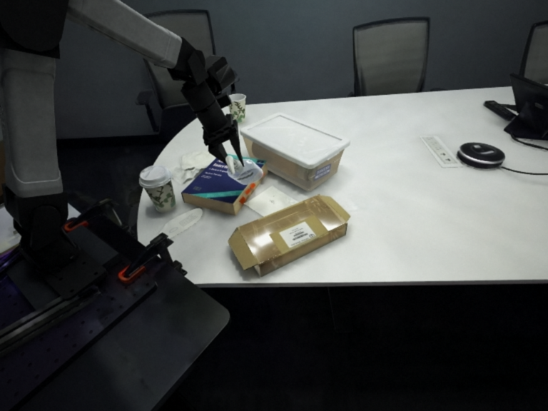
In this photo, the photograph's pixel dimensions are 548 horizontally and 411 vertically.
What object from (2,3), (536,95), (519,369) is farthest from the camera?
(519,369)

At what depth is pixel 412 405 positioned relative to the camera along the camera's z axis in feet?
3.493

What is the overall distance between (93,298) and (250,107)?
1191mm

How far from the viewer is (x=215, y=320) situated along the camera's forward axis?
18.03 inches

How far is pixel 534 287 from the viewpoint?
4.585 feet

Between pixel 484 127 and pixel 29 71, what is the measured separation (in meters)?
1.422

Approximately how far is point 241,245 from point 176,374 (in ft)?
1.044

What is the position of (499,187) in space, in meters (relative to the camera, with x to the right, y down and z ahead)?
(0.687, -0.056, 0.874)

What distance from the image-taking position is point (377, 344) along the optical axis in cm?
123.6

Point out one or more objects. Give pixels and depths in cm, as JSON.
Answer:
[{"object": "white napkin", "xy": [179, 170], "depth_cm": 102.4}, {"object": "brown cardboard box", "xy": [282, 229], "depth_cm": 70.9}, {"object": "clear sanitizer bottle", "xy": [255, 174], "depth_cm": 75.3}]

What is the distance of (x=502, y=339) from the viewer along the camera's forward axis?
1225mm

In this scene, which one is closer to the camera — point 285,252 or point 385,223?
point 285,252

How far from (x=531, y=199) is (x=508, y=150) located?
282 millimetres

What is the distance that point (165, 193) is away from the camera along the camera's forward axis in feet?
2.709

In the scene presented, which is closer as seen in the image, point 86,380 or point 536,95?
point 86,380

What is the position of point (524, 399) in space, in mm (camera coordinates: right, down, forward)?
(928, 720, 1059)

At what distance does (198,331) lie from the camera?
44.6 centimetres

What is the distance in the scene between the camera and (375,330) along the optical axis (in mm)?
1285
